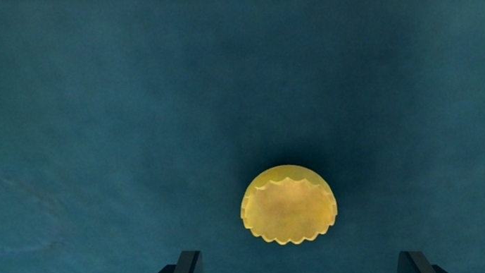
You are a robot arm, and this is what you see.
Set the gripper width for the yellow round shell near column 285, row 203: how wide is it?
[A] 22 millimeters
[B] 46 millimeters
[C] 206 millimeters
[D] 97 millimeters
[B]
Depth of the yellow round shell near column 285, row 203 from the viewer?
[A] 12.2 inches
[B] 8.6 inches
[B]
